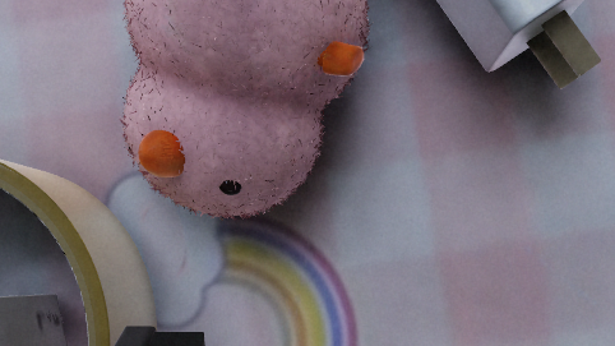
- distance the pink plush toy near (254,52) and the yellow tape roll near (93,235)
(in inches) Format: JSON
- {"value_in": 2}
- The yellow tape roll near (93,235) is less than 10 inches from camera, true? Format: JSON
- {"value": true}
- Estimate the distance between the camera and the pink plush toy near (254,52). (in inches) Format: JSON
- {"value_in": 6}
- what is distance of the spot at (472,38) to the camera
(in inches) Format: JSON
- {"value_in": 8}
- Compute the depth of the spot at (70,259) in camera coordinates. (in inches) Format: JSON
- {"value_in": 7}
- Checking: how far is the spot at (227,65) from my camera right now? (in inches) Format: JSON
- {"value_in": 6}
